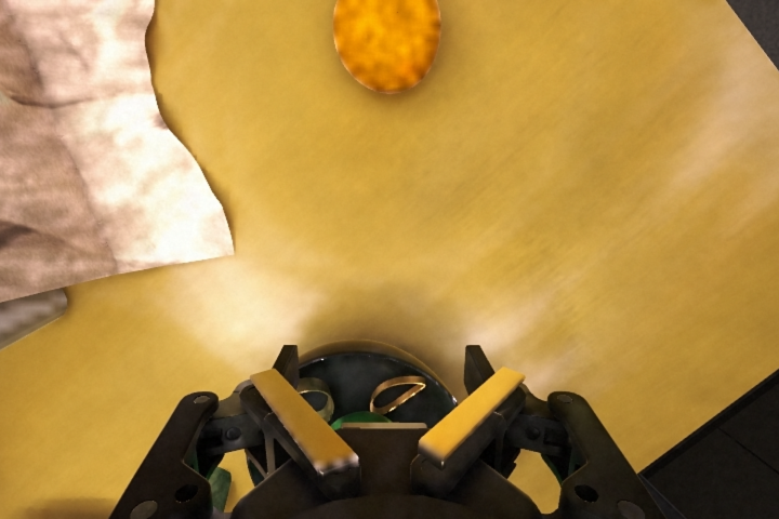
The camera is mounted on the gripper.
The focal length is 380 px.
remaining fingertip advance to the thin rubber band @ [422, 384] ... 3.7 inches.
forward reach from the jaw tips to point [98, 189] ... 4.5 inches.
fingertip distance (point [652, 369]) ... 11.1 inches.
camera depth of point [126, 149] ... 11.7 inches.
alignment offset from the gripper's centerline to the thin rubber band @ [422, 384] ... 1.4 inches right and 3.1 inches down.
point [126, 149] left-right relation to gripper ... Left.
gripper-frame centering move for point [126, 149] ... 7.7 inches left and 4.3 inches up.
